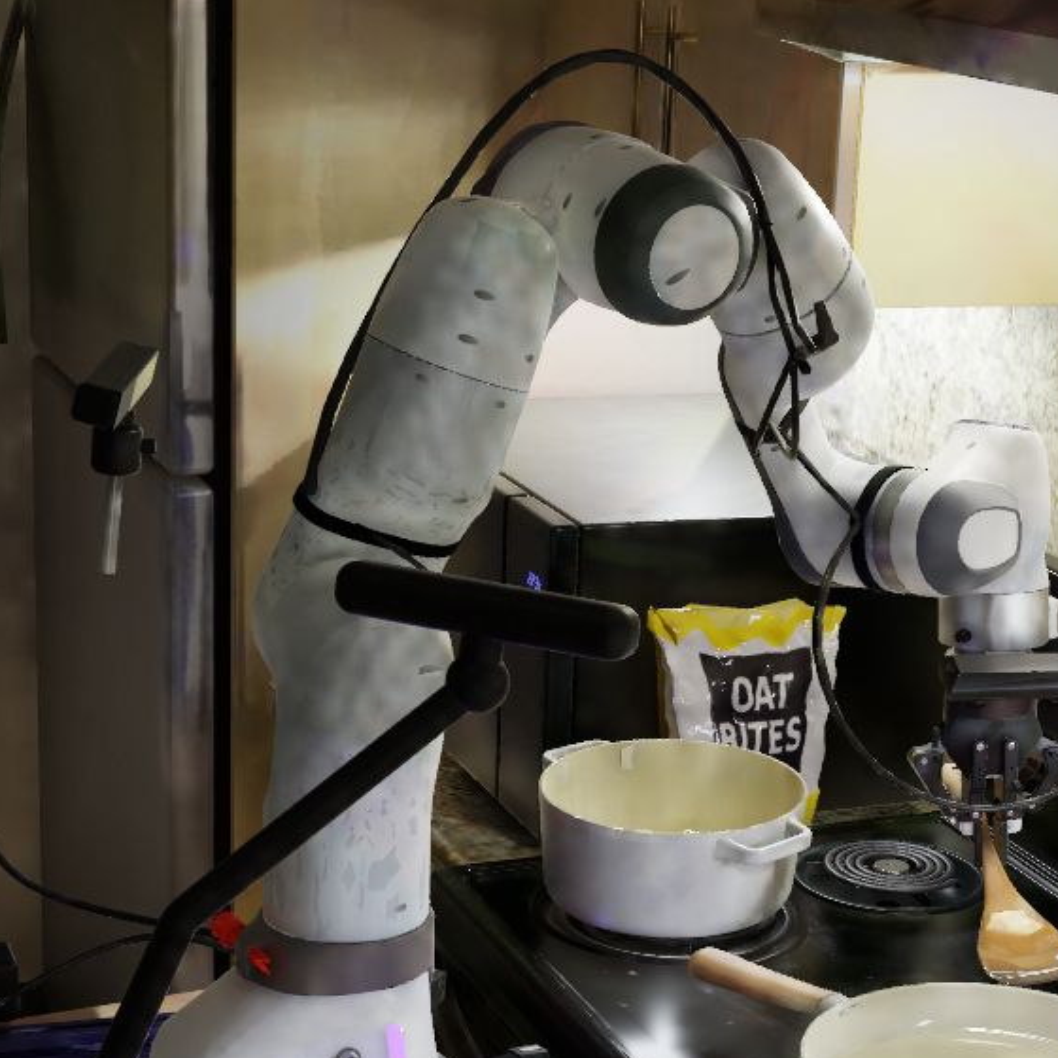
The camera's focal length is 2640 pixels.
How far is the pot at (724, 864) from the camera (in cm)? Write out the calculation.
Real size ≈ 24.2 cm
Edge pixels: (542, 837), (810, 837)
Size in pixels = 810 − 542 = 268 px
Distance = focal length × real size ÷ size in pixels = 2640 × 24.2 ÷ 268 = 238.4 cm
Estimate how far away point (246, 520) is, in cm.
310.0
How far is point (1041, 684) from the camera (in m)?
2.02
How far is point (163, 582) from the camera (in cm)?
316.7
